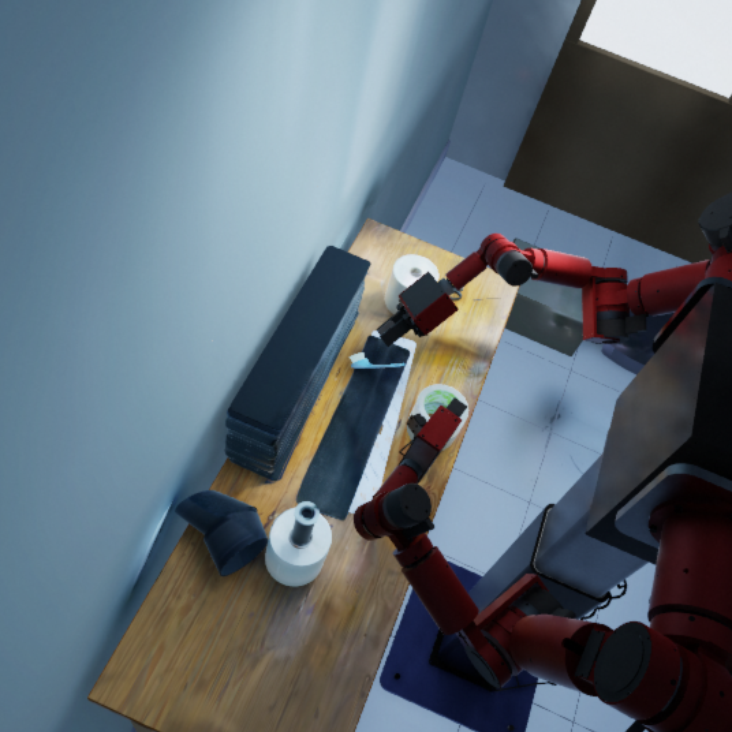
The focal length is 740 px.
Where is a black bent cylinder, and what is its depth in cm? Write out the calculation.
Pixel: (231, 533)
Opposite edges: (210, 554), (263, 527)
Size in pixels = sqrt((263 - 210)**2 + (554 - 527)**2) = 59 px
True size ~ 9.8 cm
Depth = focal length * true size / size in pixels = 740 * 9.8 / 59 = 122.9 cm
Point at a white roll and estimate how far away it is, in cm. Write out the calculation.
Pixel: (279, 557)
Opposite edges: (267, 542), (326, 554)
Size in pixels = sqrt((326 - 267)**2 + (554 - 542)**2) = 60 px
True size ~ 10.0 cm
Depth = focal length * true size / size in pixels = 740 * 10.0 / 60 = 123.3 cm
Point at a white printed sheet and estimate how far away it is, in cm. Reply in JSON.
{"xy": [373, 473], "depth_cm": 146.5}
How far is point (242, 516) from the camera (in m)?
1.264
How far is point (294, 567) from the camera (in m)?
1.239
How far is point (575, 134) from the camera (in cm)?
295.3
